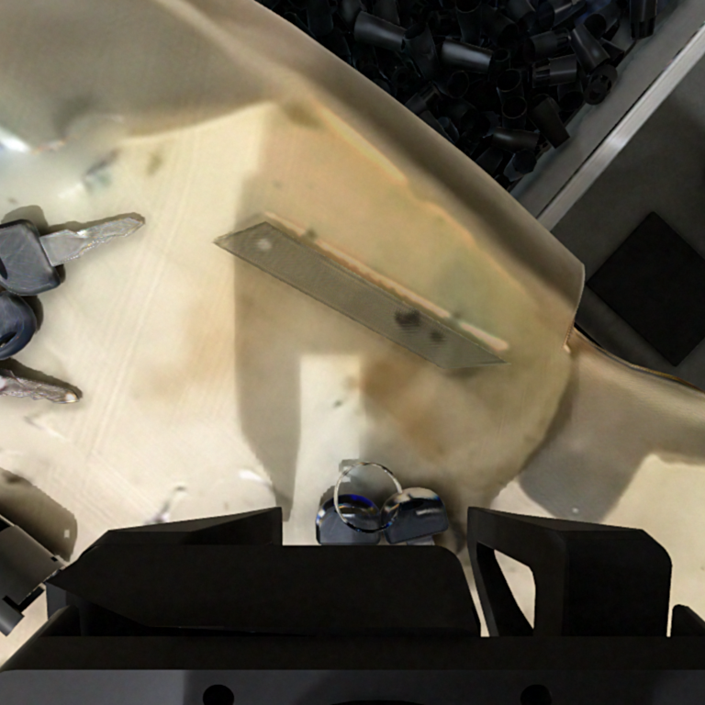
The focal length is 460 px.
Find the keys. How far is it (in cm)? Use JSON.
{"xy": [415, 504], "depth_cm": 16.4}
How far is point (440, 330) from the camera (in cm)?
16.0
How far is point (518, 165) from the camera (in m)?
0.497
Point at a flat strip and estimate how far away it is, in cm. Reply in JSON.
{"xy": [305, 274], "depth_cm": 15.8}
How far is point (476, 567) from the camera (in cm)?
14.7
